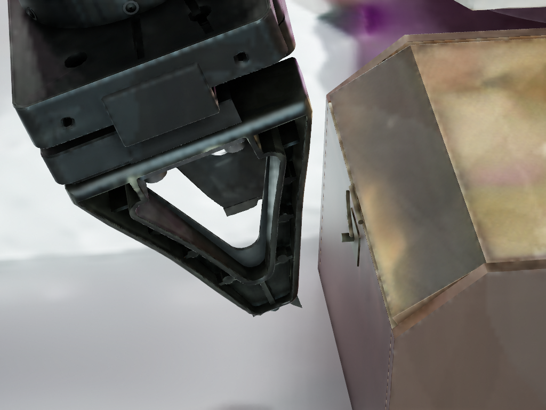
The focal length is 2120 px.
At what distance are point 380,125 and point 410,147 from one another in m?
0.017

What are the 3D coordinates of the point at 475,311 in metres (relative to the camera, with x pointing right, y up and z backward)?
(0.051, -0.027, -0.531)

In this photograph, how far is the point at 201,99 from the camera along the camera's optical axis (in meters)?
0.490

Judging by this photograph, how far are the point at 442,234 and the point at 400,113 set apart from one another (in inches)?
2.21

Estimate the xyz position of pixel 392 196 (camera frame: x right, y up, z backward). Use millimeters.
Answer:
(32, 2, -568)

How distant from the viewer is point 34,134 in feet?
1.614

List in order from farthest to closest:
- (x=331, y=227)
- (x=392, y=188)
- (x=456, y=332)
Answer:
(x=331, y=227) > (x=392, y=188) > (x=456, y=332)

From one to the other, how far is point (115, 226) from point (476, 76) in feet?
0.422

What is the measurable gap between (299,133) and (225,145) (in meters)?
0.022

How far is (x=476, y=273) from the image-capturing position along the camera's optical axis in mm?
527

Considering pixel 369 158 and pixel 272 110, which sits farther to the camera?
pixel 369 158

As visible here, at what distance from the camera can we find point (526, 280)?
1.730ft

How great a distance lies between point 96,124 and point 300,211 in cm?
7.1

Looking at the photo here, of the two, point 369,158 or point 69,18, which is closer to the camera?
point 69,18

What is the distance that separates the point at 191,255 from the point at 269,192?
2.6 centimetres

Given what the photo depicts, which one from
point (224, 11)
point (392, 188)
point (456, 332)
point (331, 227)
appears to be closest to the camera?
point (224, 11)

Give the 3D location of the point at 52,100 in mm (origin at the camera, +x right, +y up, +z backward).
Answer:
(-50, 24, -486)

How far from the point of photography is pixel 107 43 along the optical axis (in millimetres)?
495

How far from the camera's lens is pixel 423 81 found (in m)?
0.595

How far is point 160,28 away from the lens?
0.492 metres

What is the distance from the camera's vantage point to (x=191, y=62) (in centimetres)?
48.5

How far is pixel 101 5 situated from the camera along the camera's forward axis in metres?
0.499

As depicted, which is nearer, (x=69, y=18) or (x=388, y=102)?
(x=69, y=18)
